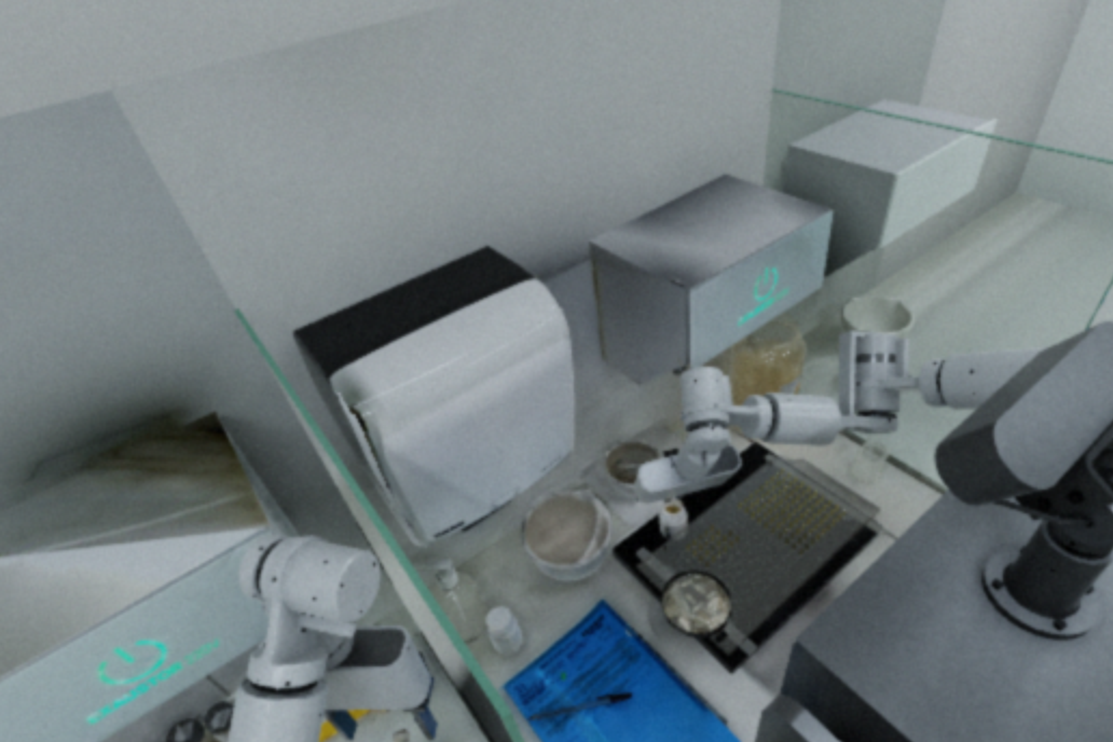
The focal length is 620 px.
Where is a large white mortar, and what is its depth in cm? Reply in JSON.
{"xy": [555, 540], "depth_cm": 120.9}
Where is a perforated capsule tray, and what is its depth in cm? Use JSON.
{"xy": [764, 587], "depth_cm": 105.0}
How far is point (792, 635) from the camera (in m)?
1.041
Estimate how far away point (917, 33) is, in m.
1.285
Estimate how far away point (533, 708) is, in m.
0.983
